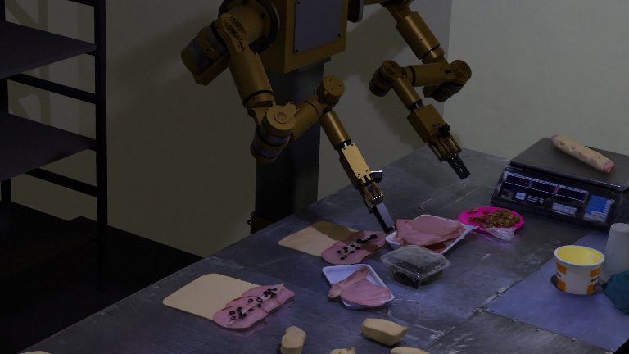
The depth of the dough sheet at pixel [201, 297] is 3.61 m.
The segment joining the pink bacon slice at pixel [350, 279] and the clear plastic container at pixel [426, 270] has a length of 0.20 m.
Width-wise, the clear plastic container at pixel [426, 270] comes in at 0.15 m.
